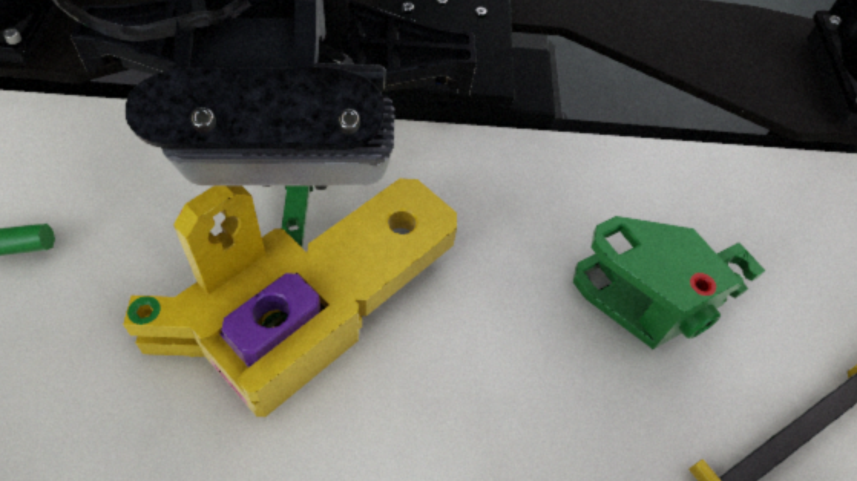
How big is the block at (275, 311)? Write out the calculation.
True span: about 4.6 cm
Endpoints: (230, 347), (309, 285)
Span in the image = sqrt((309 - 230)^2 + (347 - 285)^2) = 100 px
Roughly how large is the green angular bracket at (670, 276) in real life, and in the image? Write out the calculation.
True span: about 7.5 cm
Endpoints: (599, 223), (720, 314)
Span in the image = sqrt((720 - 599)^2 + (314 - 223)^2) = 151 px
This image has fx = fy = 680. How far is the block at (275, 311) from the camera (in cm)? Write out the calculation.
Distance = focal length * true span / span in the image = 680 * 4.6 / 100 = 31.3 cm
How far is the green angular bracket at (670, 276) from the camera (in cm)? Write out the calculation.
Distance = focal length * true span / span in the image = 680 * 7.5 / 151 = 33.8 cm
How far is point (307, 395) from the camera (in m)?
0.341
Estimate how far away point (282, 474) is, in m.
0.319
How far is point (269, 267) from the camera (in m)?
0.339
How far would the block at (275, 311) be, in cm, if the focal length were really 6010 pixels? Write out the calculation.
Distance = focal length * true span / span in the image = 6010 * 4.6 / 100 = 276.5 cm
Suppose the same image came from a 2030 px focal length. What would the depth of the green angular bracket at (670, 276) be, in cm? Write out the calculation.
Distance = focal length * true span / span in the image = 2030 * 7.5 / 151 = 100.8 cm
